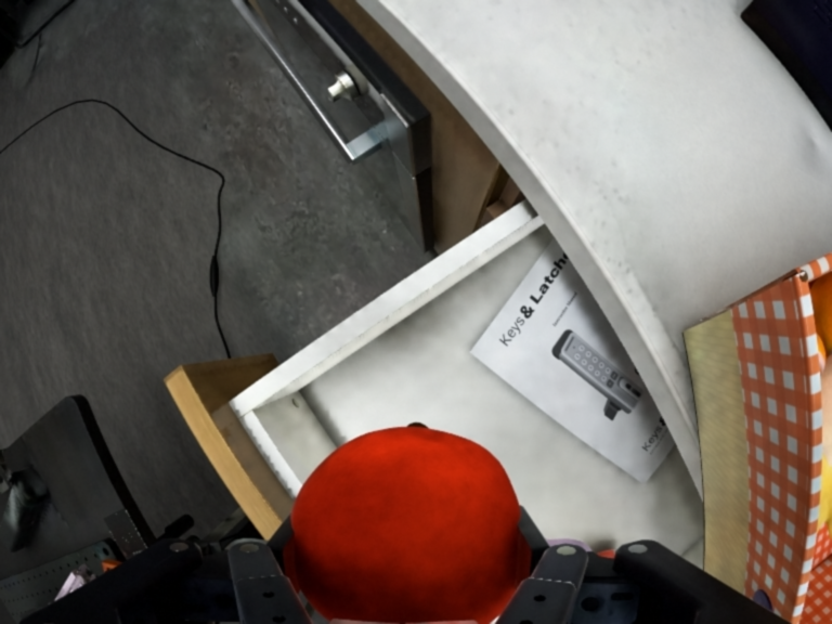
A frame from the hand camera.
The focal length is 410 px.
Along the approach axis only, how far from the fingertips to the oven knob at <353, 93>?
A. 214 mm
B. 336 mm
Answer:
A
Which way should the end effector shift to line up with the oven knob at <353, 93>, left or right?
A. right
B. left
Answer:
B
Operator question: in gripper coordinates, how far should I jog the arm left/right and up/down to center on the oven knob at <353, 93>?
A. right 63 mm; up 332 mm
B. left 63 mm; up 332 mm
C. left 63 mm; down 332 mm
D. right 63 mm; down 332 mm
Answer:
B
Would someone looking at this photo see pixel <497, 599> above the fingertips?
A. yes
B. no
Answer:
B
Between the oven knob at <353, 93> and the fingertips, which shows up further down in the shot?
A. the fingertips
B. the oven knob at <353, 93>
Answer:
A
